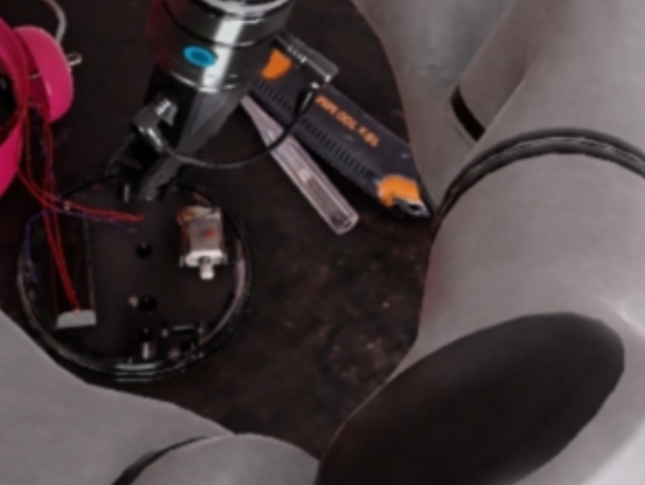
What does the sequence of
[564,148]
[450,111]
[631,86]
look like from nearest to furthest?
[564,148], [631,86], [450,111]

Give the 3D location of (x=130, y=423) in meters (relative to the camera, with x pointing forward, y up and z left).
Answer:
(0.517, -0.041, 0.043)

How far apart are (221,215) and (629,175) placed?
0.605 metres

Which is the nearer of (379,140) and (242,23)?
(242,23)

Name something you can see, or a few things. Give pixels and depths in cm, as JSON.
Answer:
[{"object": "black clock back cover", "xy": [177, 275], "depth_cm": 113.3}, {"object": "clear tester screwdriver", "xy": [331, 202], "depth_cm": 114.9}]

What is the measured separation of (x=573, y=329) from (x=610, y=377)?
20mm

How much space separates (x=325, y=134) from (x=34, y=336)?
179 mm

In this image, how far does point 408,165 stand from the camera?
1.152 metres

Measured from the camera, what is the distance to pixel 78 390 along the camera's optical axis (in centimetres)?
53.3

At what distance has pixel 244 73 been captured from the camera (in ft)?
3.187

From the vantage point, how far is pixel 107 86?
3.905 ft

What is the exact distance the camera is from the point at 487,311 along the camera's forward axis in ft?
1.553

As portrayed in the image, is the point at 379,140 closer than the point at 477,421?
No

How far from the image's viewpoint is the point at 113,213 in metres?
1.131

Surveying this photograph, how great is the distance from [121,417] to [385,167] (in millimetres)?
640

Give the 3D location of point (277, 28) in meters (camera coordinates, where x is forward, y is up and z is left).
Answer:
(0.946, 0.089, 0.019)

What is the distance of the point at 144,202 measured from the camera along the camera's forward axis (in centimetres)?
115.3

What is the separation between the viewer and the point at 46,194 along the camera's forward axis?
110.9 centimetres
